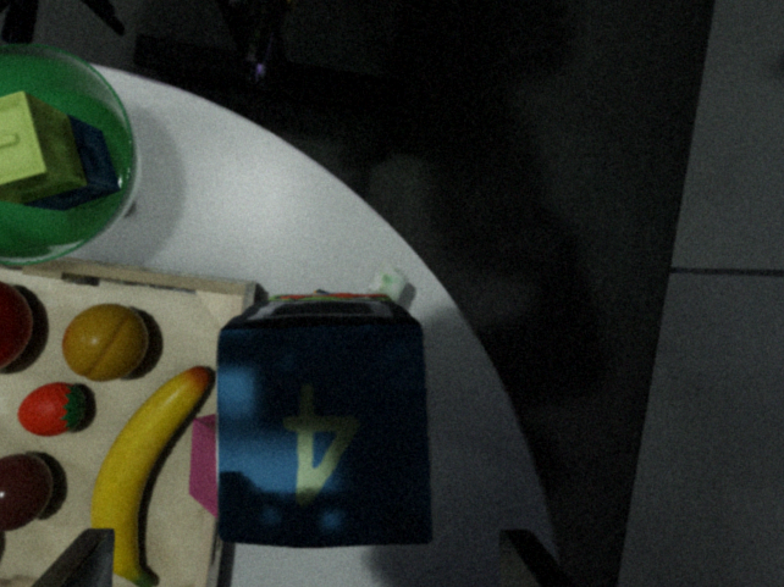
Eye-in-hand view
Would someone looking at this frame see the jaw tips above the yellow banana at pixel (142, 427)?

No.

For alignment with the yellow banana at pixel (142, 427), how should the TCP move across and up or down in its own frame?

To line the gripper up with the yellow banana at pixel (142, 427) in its own frame, it should move 13.4 cm to the left and 5.4 cm down.

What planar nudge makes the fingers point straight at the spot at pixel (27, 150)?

Depth aside, aligning with the spot at pixel (27, 150) needs a move of 18.3 cm to the left and 14.2 cm up.

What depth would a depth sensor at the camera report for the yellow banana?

The yellow banana is at a depth of 38.0 cm.

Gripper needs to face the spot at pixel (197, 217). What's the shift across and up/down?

Getting the TCP in line with the spot at pixel (197, 217) takes 10.2 cm to the left and 11.1 cm up.

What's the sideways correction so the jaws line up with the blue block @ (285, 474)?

Measured left/right from the fingertips, the blue block @ (285, 474) sits 1.0 cm to the left.

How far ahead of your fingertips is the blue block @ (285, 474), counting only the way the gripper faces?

Moving straight along its axis, the tool tip reaches the level of the blue block @ (285, 474) after 5.1 cm.

